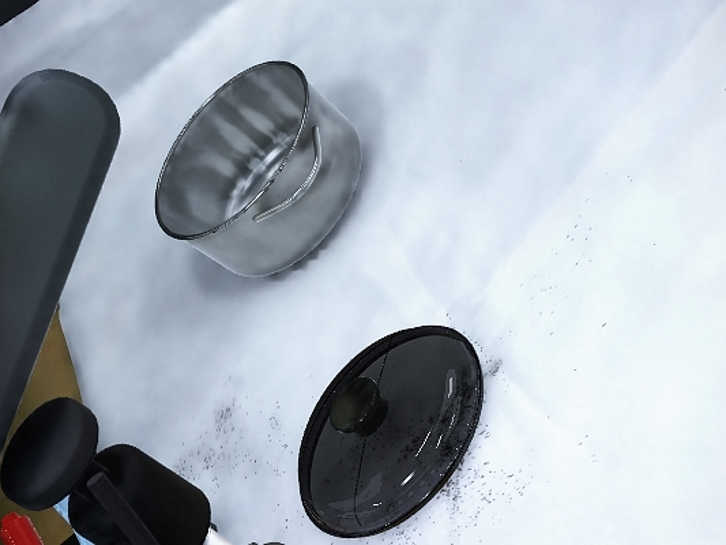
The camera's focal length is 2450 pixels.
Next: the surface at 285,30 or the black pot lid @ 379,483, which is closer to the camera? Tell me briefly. Going with the black pot lid @ 379,483.
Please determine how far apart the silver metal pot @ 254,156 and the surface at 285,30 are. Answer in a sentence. My estimate is 0.11 m.
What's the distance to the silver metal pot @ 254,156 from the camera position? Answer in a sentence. It's 1.49 m away.
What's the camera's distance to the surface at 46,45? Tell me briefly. Estimated at 1.64 m.
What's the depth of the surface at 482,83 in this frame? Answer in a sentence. The camera is 1.38 m from the surface at 482,83.
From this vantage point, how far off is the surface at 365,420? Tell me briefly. Approximately 1.23 m.
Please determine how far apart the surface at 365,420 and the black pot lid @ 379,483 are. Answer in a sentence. I get 0.03 m.
